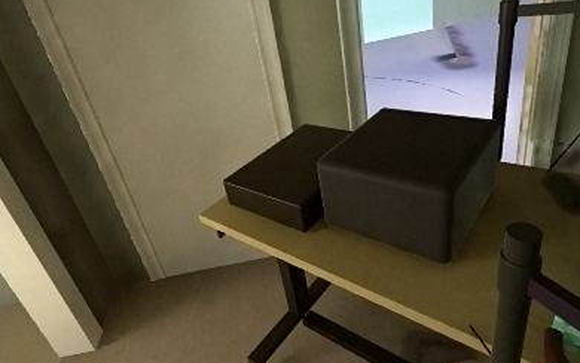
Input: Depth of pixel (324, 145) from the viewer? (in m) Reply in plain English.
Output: About 1.23 meters from the camera.
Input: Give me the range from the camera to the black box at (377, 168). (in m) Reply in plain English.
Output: Maybe 0.85 meters.
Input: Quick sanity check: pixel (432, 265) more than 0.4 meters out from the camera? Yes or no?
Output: yes
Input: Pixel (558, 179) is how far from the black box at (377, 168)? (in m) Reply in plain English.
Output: Best guess: 0.55 meters.
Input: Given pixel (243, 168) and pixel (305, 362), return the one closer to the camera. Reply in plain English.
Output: Pixel (243, 168).
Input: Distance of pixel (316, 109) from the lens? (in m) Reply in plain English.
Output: Depth: 1.81 meters.
